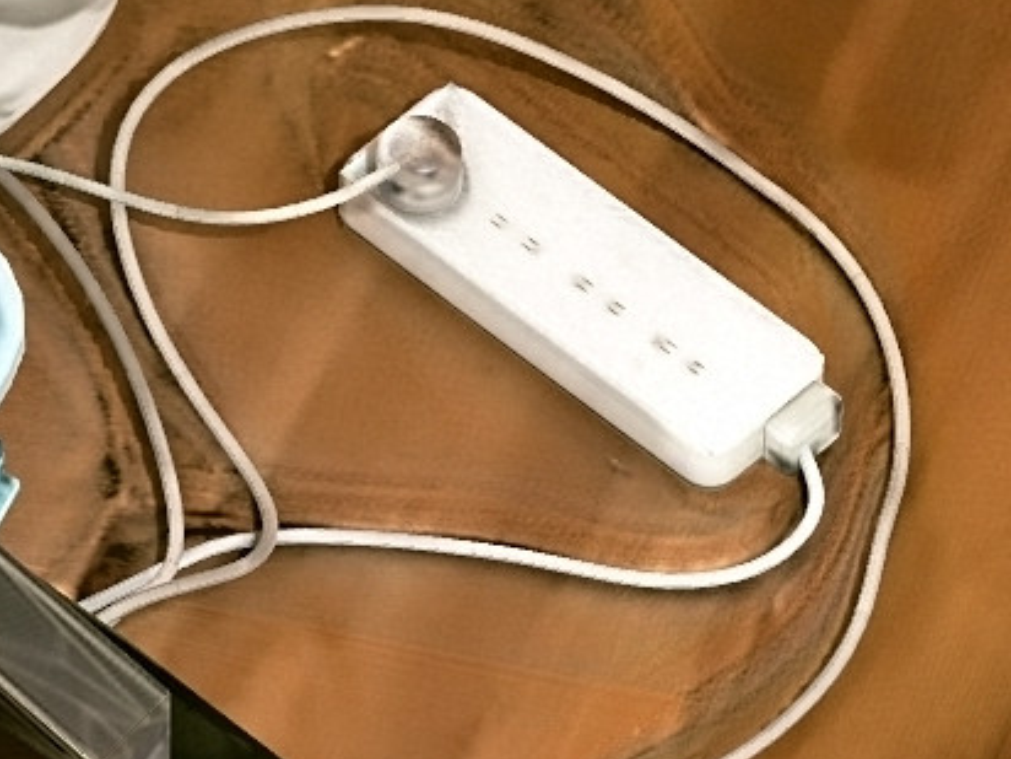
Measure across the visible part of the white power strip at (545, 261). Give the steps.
Actual size ≈ 20.2 cm
Opposite edges: (378, 136), (799, 451)
Size in pixels = √((799 − 378)² + (451 − 136)²) = 526 px
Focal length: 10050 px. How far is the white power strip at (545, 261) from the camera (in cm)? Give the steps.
Distance from the camera = focal length × actual size / size in pixels = 10050 × 20.2 / 526 = 386.0 cm
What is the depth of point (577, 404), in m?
3.773
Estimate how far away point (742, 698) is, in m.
3.688
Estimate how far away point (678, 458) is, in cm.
373.5
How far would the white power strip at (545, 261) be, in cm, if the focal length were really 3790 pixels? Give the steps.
Distance from the camera = focal length × actual size / size in pixels = 3790 × 20.2 / 526 = 145.5 cm
